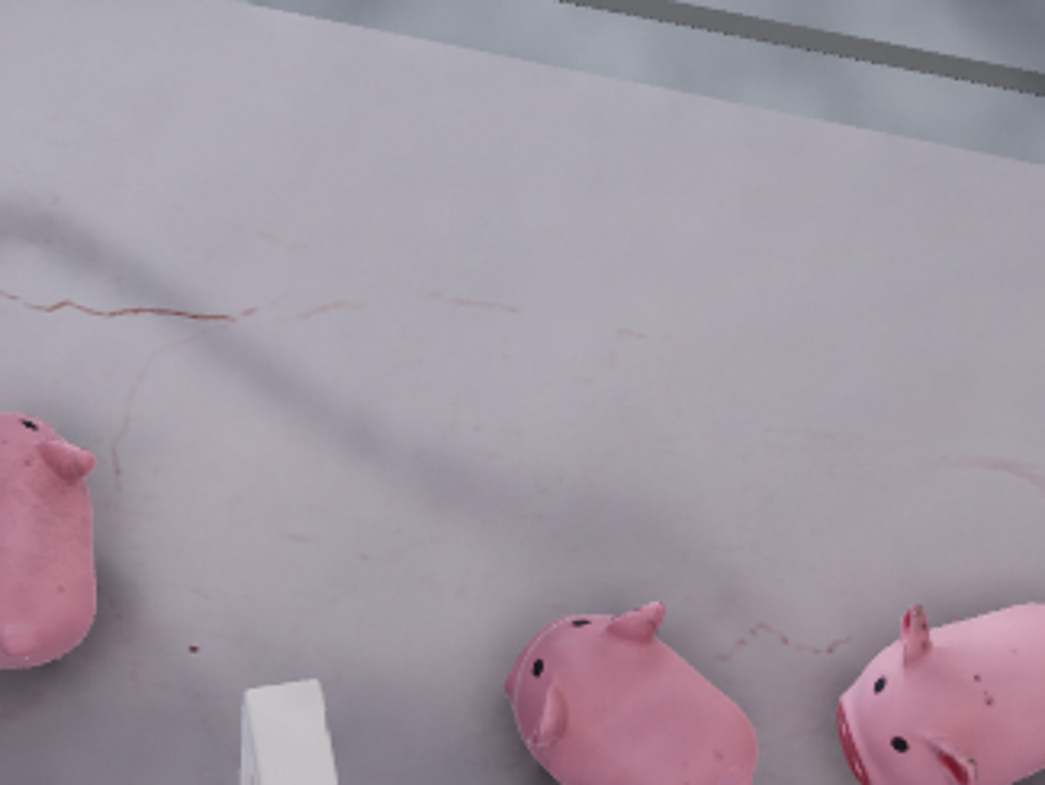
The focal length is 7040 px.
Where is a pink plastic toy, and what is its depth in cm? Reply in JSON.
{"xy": [699, 757], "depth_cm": 123.9}
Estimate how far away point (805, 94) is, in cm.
131.8
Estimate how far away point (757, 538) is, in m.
1.284
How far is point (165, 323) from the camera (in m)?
1.294
